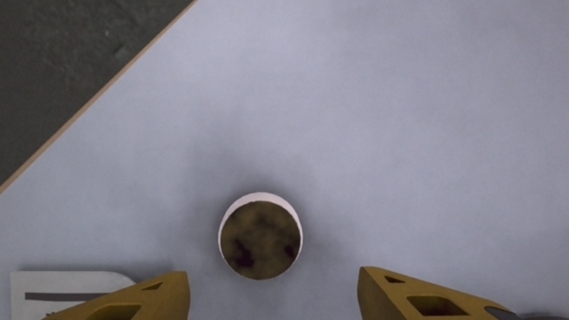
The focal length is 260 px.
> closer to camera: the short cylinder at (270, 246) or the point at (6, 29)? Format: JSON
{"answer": "short cylinder at (270, 246)"}
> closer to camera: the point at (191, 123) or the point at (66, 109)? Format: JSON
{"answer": "point at (191, 123)"}
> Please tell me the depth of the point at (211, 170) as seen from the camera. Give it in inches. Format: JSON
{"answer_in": 4.7}
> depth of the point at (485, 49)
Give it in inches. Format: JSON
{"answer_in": 5.0}
